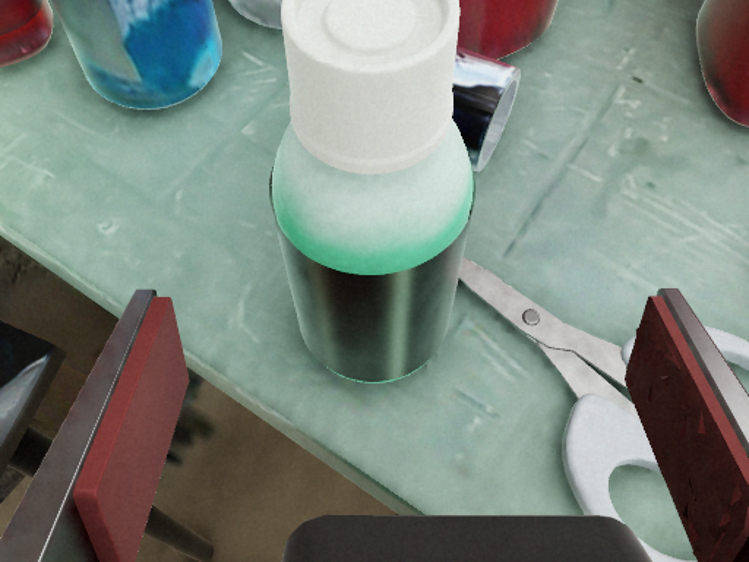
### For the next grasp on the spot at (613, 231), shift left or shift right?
Right

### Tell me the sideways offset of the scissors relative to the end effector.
6 centimetres to the right

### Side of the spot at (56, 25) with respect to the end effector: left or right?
Left

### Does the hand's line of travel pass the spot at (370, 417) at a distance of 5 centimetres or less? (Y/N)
N

